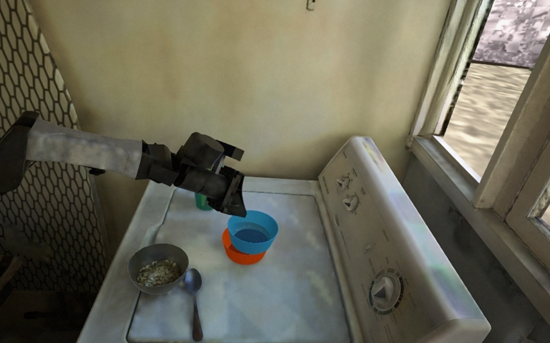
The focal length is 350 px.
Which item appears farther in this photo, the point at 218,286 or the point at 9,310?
the point at 9,310

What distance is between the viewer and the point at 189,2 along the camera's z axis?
0.96 m

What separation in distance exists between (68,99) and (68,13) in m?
0.23

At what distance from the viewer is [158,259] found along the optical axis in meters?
0.80

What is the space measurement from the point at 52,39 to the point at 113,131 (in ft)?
0.99

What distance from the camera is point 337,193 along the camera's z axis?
40.51 inches

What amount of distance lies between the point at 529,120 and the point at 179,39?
2.908 ft

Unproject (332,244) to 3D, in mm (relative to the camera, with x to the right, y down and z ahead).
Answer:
(152, 196, 937)

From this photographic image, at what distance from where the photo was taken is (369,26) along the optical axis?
101.0 cm

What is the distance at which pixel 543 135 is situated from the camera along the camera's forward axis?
714mm

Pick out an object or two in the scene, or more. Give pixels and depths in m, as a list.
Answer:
- metal spoon (193, 280): 0.784 m
- grey bowl (144, 254): 0.780 m
- oats (140, 277): 0.754 m
- blue bowl (249, 241): 0.842 m
- large washer dial (379, 291): 0.683 m

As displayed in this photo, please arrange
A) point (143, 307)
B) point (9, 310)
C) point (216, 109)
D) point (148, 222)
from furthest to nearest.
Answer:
1. point (9, 310)
2. point (216, 109)
3. point (148, 222)
4. point (143, 307)

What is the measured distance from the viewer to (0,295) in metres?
0.98

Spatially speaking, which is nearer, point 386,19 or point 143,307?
point 143,307

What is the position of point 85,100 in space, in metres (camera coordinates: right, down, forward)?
(-0.580, -0.217, 1.082)

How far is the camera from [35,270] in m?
1.28

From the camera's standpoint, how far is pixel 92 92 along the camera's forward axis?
107.0cm

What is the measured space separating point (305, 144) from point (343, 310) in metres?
0.58
